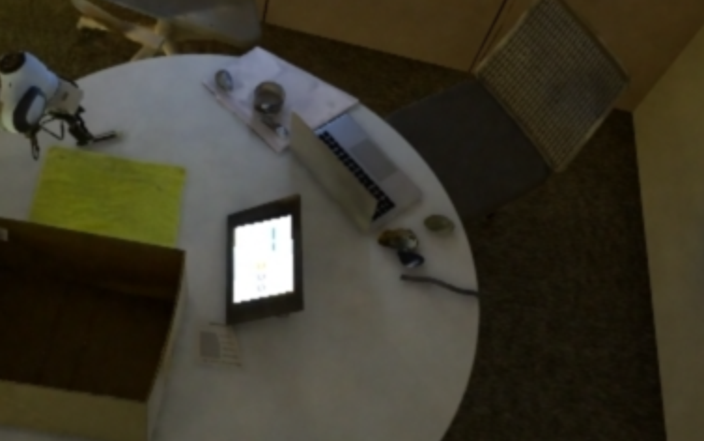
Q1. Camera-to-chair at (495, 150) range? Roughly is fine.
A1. The depth at the chair at (495, 150) is 2.9 m.

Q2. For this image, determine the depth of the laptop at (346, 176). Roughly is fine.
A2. Along the camera's viewing axis, the laptop at (346, 176) is 2.2 m out.

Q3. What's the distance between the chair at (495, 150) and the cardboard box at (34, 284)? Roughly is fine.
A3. The direct distance between the chair at (495, 150) and the cardboard box at (34, 284) works out to 1.5 m.

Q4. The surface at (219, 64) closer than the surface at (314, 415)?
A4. Nope.

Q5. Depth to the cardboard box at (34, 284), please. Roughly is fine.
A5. The camera sees the cardboard box at (34, 284) at a depth of 2.1 m.

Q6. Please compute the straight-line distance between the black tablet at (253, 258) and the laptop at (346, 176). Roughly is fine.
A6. Straight-line distance, the black tablet at (253, 258) to the laptop at (346, 176): 0.3 m.

